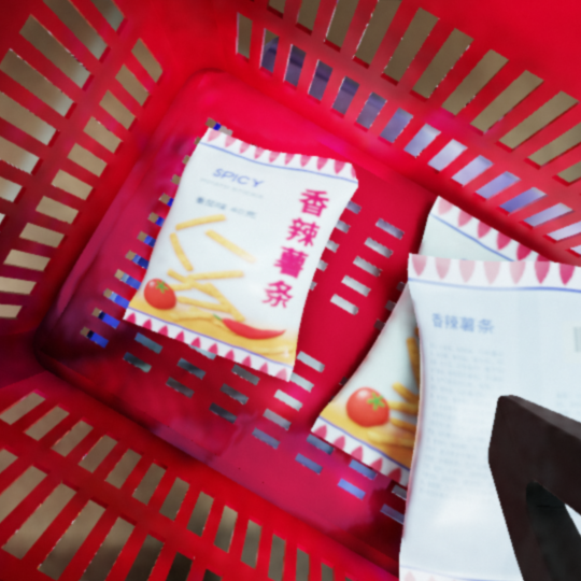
the white bag at (252, 269) depth - 0.26 meters
the spot at (566, 429) depth - 0.08 meters
the spot at (436, 323) depth - 0.25 meters
the spot at (328, 20) depth - 0.21 meters
the spot at (549, 50) depth - 0.17 meters
the spot at (305, 40) depth - 0.23 meters
camera-to-spot at (246, 436) distance - 0.29 meters
